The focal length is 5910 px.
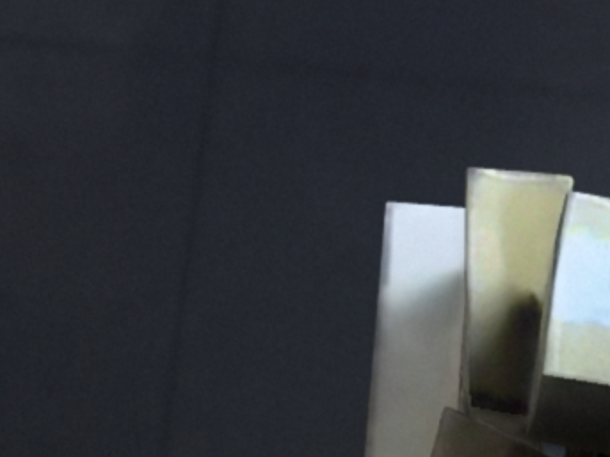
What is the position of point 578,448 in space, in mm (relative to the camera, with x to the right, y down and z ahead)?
(173, 139, 3726)

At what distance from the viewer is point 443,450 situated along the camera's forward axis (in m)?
3.74

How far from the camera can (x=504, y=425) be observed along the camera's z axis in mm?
3780

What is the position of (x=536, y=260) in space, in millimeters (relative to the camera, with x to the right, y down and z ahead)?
(150, 21, 3825)

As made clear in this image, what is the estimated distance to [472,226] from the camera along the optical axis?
12.588ft

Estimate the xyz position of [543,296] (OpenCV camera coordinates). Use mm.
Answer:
(154, 44, 3812)

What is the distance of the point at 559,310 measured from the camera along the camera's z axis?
367.7cm

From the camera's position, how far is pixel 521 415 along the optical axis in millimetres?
3767

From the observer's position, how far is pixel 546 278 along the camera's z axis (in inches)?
150.36

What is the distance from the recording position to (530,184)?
3.85 m

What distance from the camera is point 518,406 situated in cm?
376.9

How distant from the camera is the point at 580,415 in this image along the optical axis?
3.69m
